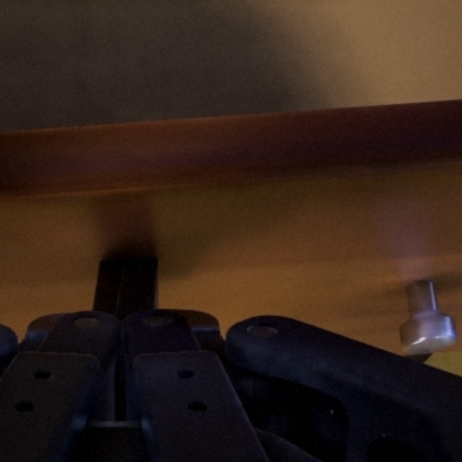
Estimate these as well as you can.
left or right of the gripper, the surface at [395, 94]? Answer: Right for the surface at [395, 94].
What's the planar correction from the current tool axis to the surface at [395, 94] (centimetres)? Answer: Go 8.9 cm to the right and 3.5 cm up.
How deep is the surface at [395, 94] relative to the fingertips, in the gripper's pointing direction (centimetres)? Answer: Roughly 11.1 cm ahead of the tips.
